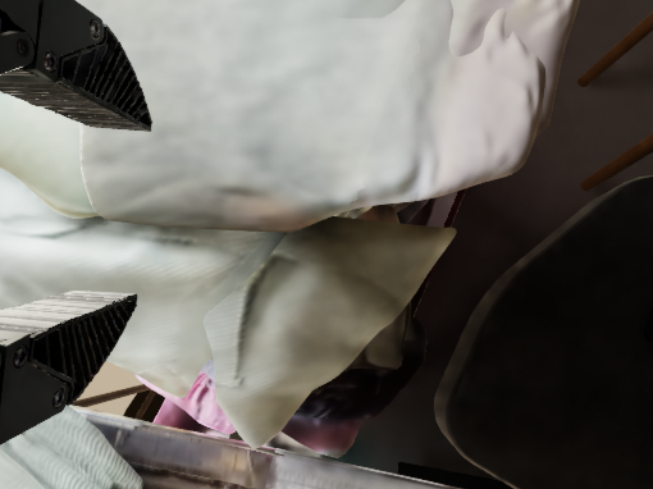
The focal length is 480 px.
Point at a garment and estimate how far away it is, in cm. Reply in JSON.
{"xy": [315, 323], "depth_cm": 24.2}
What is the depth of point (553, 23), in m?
0.238
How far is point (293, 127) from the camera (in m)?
0.235
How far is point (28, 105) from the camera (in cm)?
26.7
